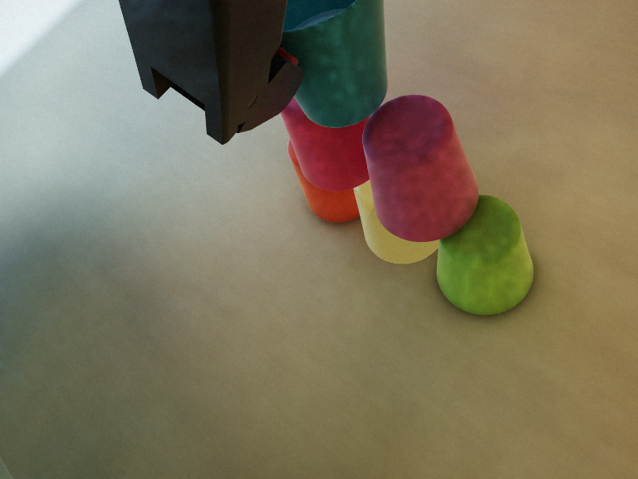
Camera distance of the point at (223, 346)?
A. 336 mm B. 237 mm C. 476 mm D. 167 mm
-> C.
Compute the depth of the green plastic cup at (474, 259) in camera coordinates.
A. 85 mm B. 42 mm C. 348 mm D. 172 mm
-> C.
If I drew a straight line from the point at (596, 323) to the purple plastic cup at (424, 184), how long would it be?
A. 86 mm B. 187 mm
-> B.
